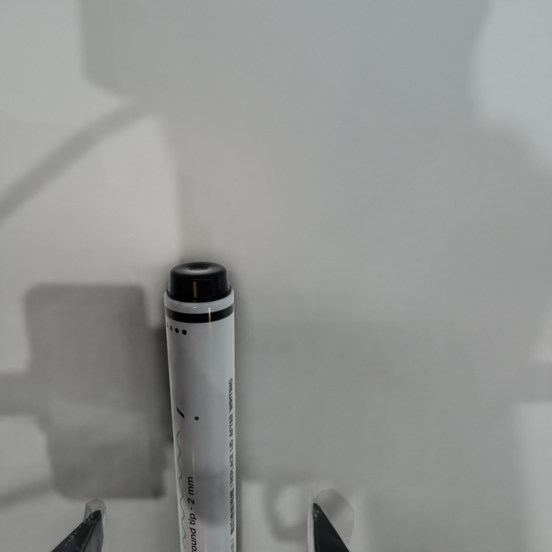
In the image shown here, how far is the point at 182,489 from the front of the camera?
0.109 metres

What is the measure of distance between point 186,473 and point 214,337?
3.6cm

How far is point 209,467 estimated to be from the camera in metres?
0.105

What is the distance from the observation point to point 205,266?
100 millimetres

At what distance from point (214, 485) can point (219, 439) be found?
0.041ft

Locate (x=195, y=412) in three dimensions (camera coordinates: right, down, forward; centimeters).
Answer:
(-1.8, 3.1, 10.0)

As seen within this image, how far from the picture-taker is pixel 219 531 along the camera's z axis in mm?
112

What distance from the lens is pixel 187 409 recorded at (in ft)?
0.328

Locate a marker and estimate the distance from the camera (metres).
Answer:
(208, 511), 0.108 metres

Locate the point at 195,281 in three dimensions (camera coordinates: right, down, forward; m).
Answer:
(-0.017, 0.001, 0.092)

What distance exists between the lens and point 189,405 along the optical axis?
99 mm

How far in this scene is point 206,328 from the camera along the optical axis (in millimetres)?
94

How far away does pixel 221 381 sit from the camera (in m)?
0.100
